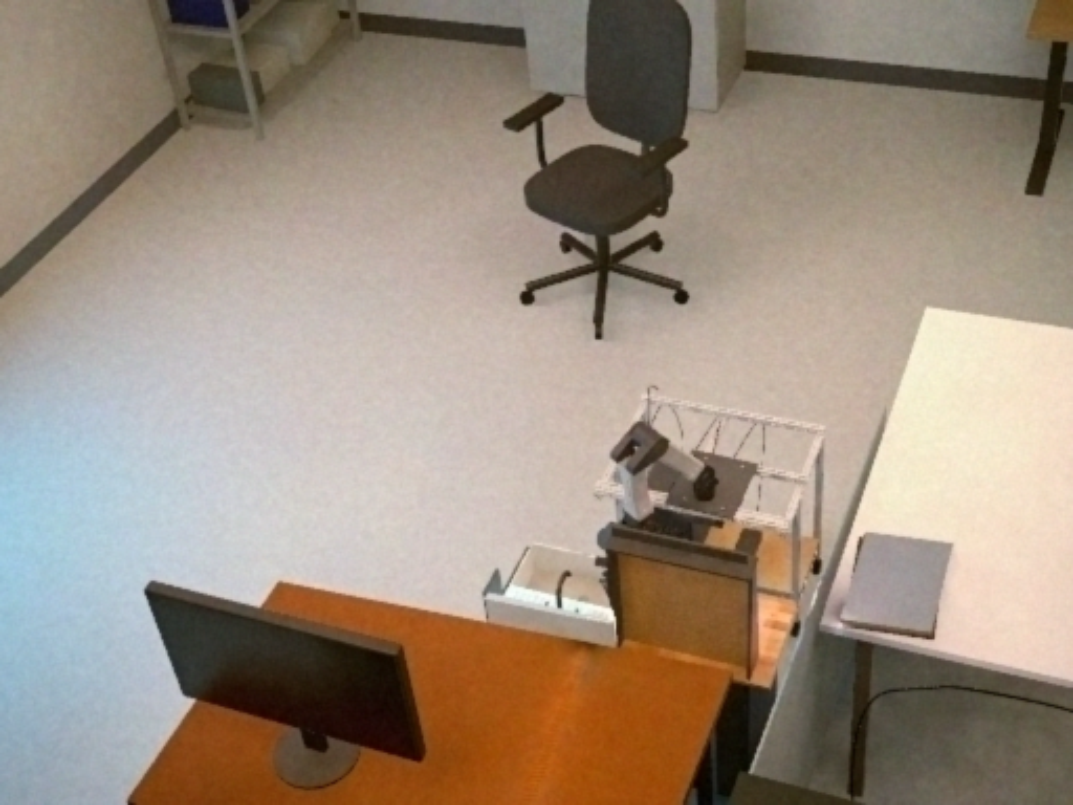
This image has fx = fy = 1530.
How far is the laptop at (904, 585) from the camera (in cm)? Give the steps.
Physical size ≈ 20.7 cm
Edges: (853, 575), (940, 593)
Size in the image = √((940 - 853)² + (593 - 575)²) = 89 px
Distance from the camera = focal length × physical size / size in the image = 1530 × 20.7 / 89 = 355.9 cm
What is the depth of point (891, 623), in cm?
357.5
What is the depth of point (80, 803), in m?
4.28
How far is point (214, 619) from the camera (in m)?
3.18
